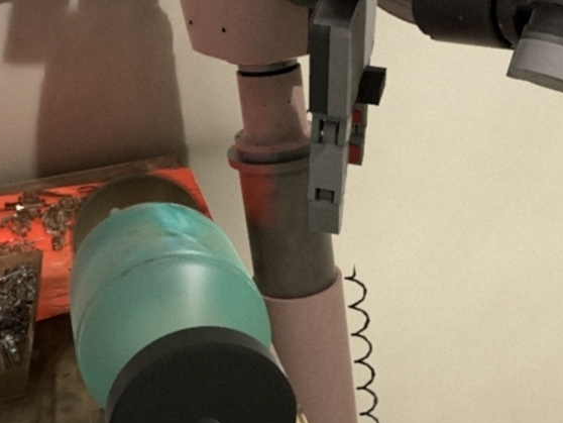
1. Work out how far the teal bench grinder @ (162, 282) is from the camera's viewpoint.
about 0.83m
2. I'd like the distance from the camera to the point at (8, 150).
about 1.83m
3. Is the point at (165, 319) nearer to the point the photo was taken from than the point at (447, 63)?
yes
